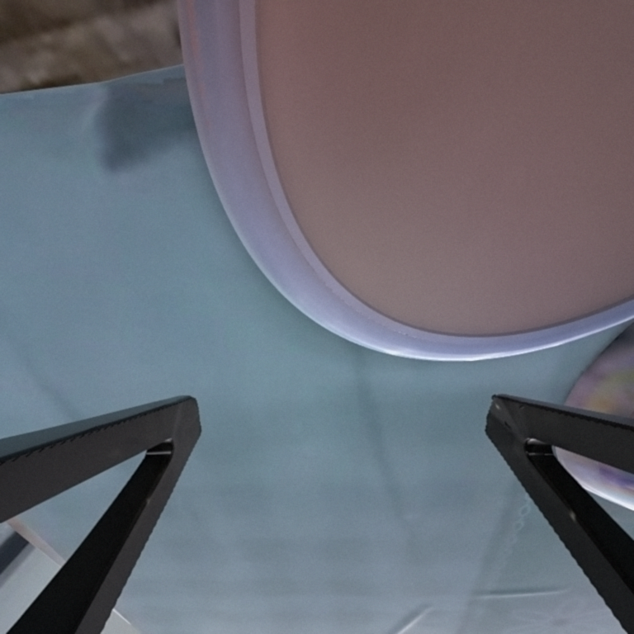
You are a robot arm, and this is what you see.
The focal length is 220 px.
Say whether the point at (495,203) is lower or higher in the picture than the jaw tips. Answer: In the picture, the point at (495,203) appears higher than the jaw tips.
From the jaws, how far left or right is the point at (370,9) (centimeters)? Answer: Estimate: 0.5 cm to the right.
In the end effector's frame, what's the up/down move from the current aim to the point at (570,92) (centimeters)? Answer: Target offset 9.3 cm up.
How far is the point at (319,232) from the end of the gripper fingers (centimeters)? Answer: Roughly 6.5 cm.
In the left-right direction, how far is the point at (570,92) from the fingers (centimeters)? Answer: Looks like 6.3 cm to the right.
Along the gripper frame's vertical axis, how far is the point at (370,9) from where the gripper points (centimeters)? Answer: Shift 11.0 cm up.
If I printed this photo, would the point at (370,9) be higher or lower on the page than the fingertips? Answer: In the photo, the point at (370,9) appears higher than the fingertips.
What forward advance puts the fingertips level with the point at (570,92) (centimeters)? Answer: 1.0 cm or so.
